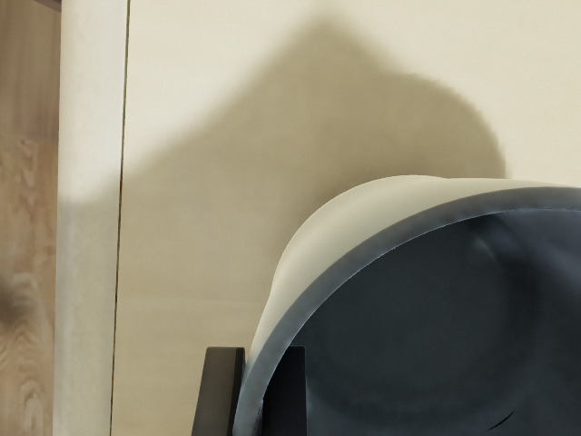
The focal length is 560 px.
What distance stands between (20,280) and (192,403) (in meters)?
0.889

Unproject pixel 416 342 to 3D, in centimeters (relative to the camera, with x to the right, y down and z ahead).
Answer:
(3.8, 3.8, 16.8)

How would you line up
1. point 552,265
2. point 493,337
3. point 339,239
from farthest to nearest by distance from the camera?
point 493,337, point 552,265, point 339,239

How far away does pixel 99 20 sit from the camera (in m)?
0.179

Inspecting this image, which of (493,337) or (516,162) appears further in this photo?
(516,162)

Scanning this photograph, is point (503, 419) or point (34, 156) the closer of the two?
point (503, 419)

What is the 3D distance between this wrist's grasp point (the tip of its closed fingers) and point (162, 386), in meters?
0.109

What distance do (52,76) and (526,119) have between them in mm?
891

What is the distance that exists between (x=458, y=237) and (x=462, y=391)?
47mm

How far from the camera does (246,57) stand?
0.600ft

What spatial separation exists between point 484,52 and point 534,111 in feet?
0.089

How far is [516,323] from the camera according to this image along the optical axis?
0.541ft

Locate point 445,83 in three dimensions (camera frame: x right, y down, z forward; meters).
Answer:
(0.052, -0.046, 0.188)

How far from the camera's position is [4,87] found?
0.918 metres

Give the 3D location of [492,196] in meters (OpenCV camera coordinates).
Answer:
(0.028, -0.003, 0.076)

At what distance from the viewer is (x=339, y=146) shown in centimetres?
19.0

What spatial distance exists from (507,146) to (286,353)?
0.131m

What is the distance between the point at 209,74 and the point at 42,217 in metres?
0.874

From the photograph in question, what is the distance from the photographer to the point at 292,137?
188 mm

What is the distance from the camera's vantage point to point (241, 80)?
0.184 metres

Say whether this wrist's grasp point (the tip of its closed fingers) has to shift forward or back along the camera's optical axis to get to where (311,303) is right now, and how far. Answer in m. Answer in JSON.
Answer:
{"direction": "back", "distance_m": 0.027}

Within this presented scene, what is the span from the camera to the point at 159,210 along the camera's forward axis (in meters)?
0.190

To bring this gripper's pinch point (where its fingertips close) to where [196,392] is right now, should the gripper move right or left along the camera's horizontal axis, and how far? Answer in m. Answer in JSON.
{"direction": "left", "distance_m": 0.028}

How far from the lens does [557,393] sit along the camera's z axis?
0.468ft

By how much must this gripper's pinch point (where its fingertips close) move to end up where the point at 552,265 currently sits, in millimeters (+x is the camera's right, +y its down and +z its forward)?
(73, -19, 37)

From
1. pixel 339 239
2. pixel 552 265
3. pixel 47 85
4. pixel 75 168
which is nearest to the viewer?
pixel 339 239

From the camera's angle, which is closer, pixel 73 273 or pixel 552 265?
pixel 552 265
